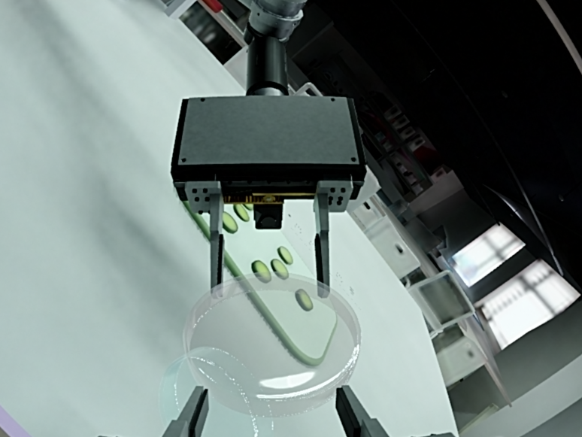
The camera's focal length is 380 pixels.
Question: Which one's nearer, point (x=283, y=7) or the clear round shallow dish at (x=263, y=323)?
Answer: clear round shallow dish at (x=263, y=323)

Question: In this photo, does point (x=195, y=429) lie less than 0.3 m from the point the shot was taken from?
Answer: yes

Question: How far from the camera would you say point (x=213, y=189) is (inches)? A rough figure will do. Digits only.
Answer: 11

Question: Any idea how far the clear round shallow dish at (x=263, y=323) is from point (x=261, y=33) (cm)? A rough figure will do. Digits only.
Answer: 31

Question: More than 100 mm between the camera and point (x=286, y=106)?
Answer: yes

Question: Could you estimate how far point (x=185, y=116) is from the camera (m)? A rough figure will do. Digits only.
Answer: 0.31

